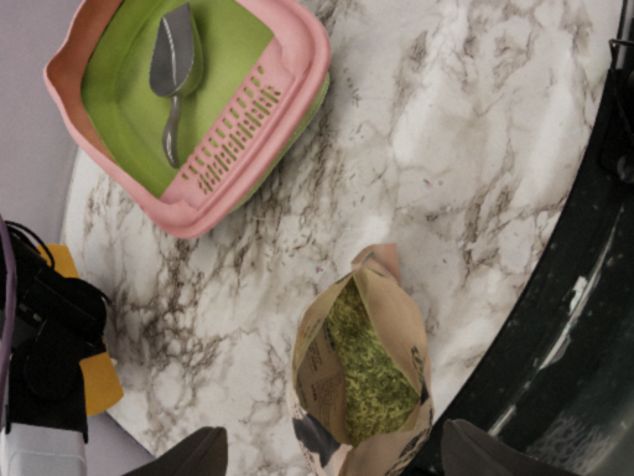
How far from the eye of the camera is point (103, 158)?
338mm

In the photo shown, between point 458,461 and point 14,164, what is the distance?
0.709m

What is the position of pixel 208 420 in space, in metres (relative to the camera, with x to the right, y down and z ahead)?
(-0.168, 0.287, 0.491)

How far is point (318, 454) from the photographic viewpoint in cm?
18.8

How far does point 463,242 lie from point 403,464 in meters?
0.221

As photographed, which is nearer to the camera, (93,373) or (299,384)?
(299,384)

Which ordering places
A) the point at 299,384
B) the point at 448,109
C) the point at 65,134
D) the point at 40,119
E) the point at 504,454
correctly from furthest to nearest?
the point at 65,134 > the point at 40,119 > the point at 448,109 > the point at 299,384 > the point at 504,454

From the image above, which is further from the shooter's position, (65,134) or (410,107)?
(65,134)

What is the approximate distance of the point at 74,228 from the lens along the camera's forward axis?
56.5cm

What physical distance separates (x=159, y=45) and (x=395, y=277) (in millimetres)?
439

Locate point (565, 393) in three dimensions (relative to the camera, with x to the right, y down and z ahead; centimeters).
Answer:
(28.2, 17.9, 31.2)

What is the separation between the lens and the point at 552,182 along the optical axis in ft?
1.001

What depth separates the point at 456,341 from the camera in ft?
1.167

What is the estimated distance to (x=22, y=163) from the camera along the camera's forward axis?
474mm

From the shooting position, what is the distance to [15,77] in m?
0.387

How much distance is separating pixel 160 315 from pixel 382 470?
0.425 meters

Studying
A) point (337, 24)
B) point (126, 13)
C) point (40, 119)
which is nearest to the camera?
point (337, 24)

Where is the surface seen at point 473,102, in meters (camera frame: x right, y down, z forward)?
(0.162, -0.138, 0.325)

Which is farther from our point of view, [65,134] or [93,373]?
[65,134]

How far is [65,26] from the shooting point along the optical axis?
418mm

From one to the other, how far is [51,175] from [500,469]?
749mm

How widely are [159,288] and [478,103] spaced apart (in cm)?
48.5

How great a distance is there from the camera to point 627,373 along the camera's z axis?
0.282 m
